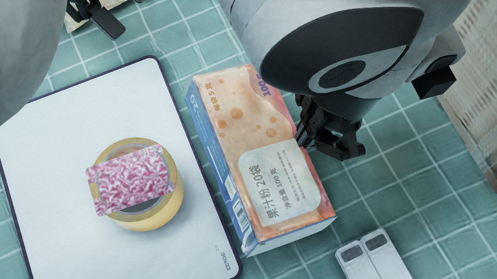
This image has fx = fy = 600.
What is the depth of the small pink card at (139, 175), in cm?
64.3
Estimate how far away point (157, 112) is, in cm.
73.0
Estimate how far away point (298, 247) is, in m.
0.676
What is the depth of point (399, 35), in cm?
37.3
